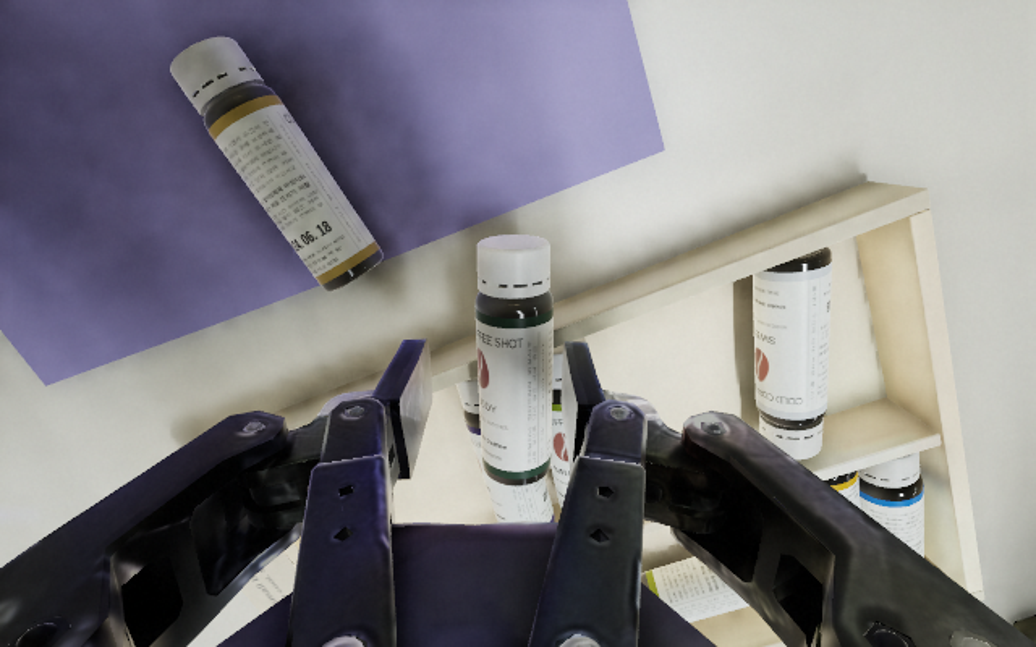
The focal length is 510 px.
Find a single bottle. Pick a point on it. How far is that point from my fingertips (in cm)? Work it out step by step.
Where the fingertips would meet: at (496, 365), depth ≈ 15.5 cm
Single bottle: at (293, 204), depth ≈ 15.7 cm
Ahead = object depth - fingertip depth = 15.7 - 15.5 = 0.2 cm
Right of the fingertips ≈ -6.3 cm
Down from the fingertips ≈ -4.9 cm
Total distance = √(ahead² + right² + down²) = √(0.2² + (-6.3)² + (-4.9)²) = 8.0 cm
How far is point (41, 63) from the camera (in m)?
0.165
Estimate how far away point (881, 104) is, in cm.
16.7
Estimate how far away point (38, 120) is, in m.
0.172
